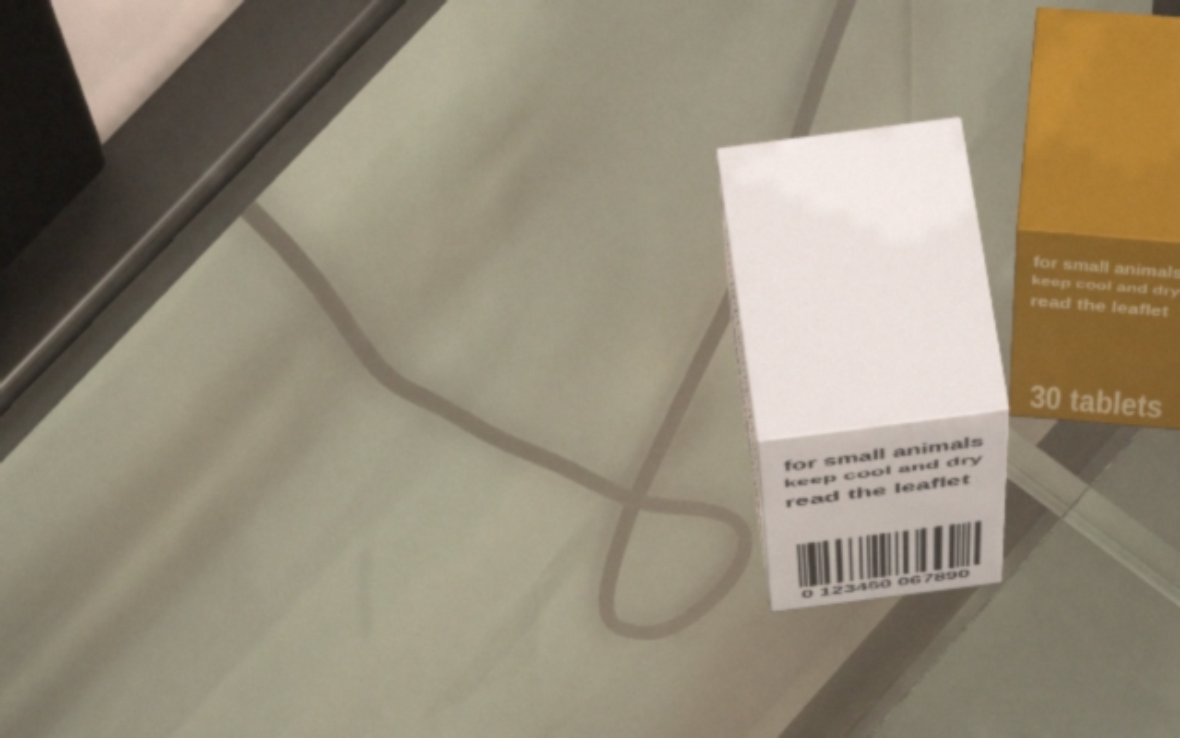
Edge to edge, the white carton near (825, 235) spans 0.062 m.
